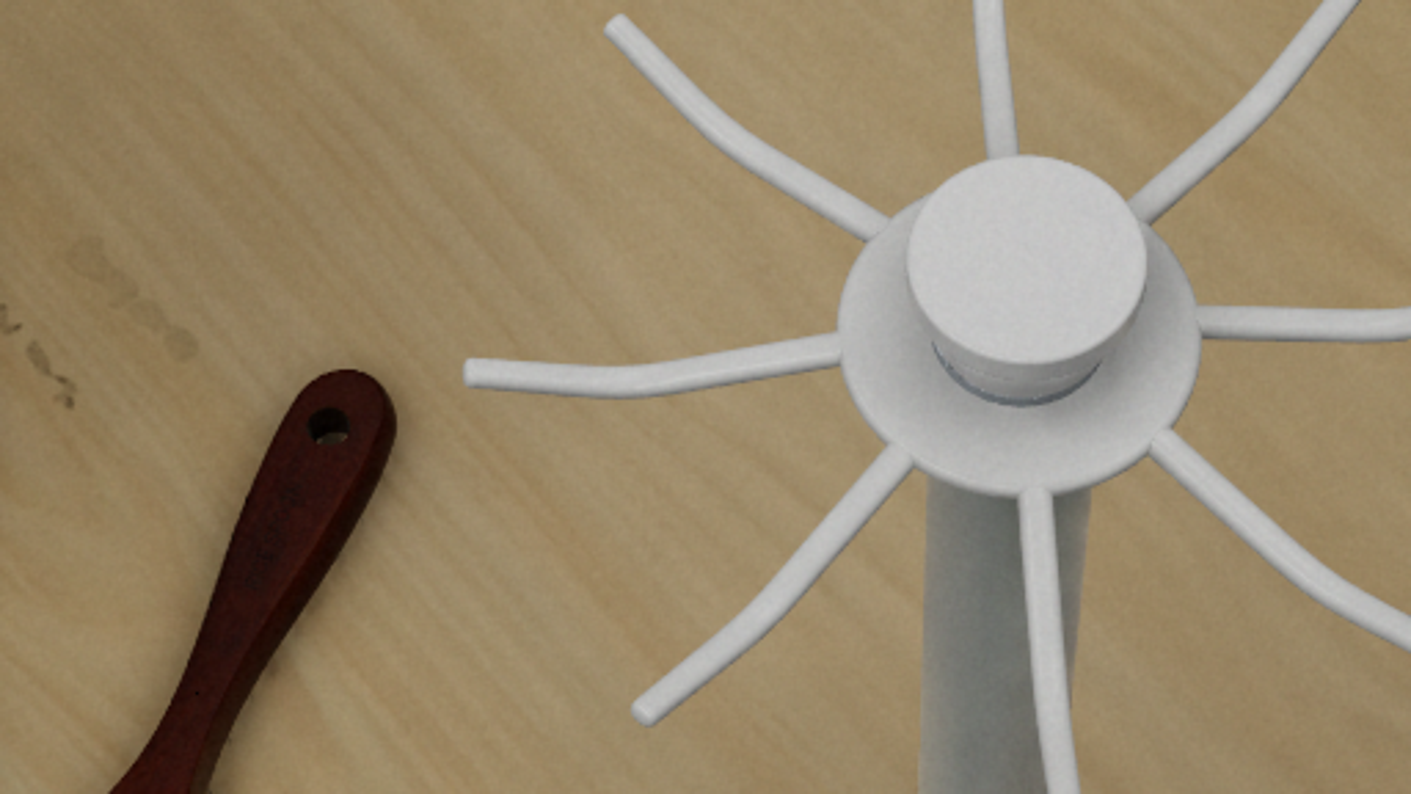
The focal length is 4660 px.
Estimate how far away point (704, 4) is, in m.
1.040
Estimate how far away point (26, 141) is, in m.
1.028
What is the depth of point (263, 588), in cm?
96.1
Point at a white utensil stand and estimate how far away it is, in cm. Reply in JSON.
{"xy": [976, 616], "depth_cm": 54.3}
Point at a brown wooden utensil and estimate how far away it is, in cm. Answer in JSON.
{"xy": [252, 621], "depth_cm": 95.7}
